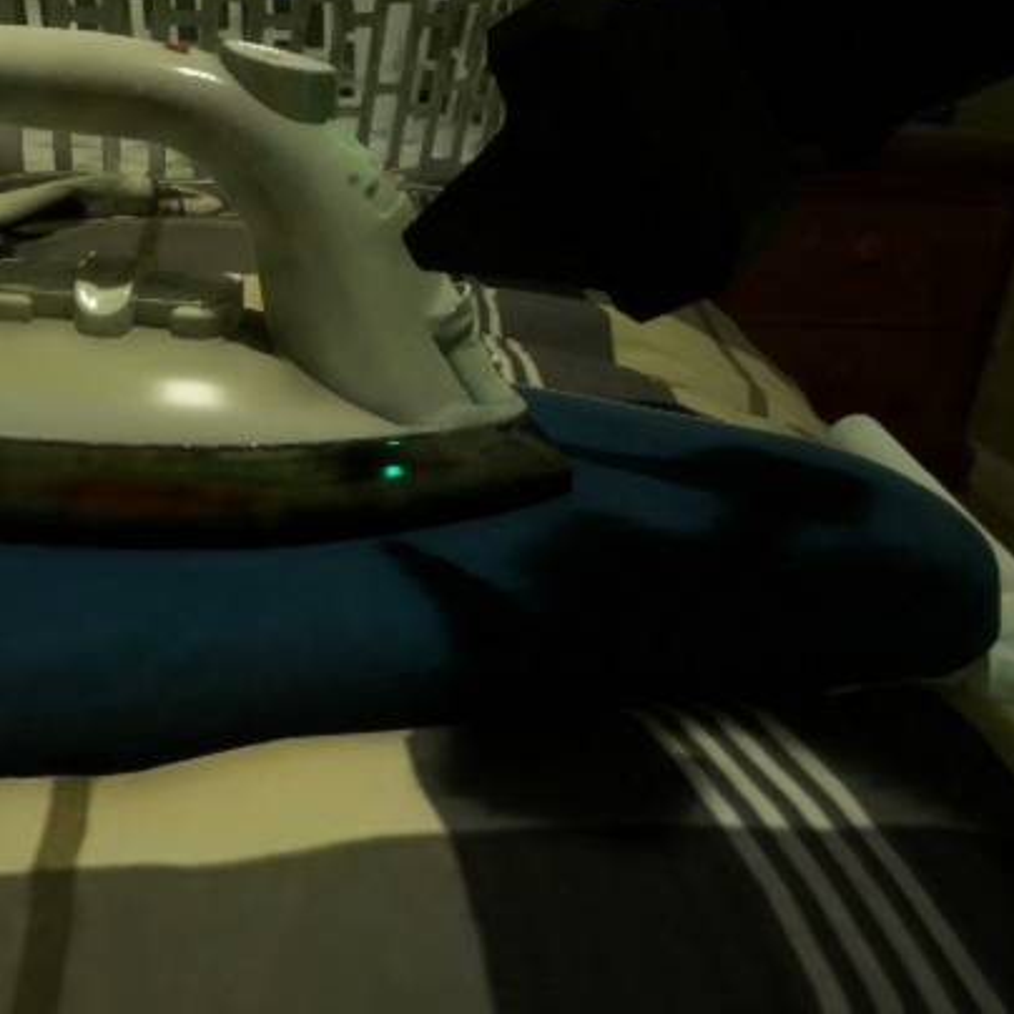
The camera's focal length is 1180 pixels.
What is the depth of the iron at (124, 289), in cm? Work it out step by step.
Real span ≈ 13.6 cm
Edges: (103, 549), (146, 40)
Span in pixels = √((146 − 103)² + (549 − 40)²) = 511 px
Depth = focal length × real span / span in pixels = 1180 × 13.6 / 511 = 31.4 cm
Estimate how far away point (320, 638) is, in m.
0.290
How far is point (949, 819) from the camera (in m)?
0.270
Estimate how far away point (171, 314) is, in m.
0.333
